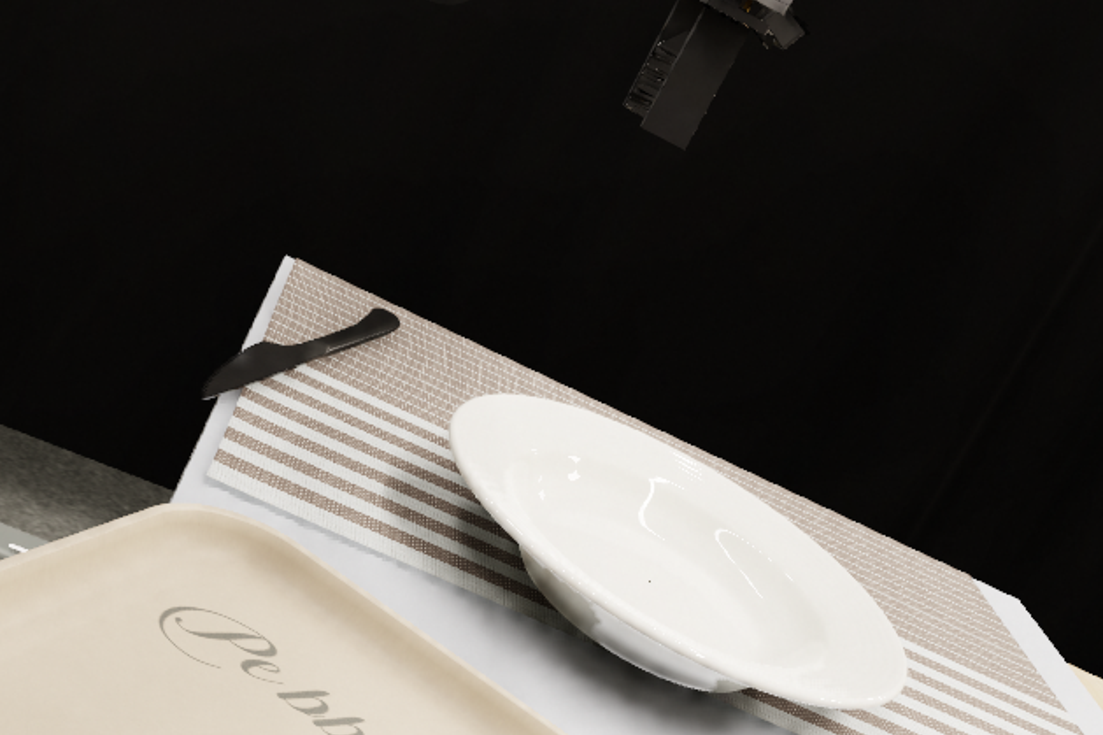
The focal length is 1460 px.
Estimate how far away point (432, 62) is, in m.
1.61
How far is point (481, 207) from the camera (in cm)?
165.8
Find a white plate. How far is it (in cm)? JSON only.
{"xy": [668, 556], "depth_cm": 63.9}
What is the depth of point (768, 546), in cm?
65.8
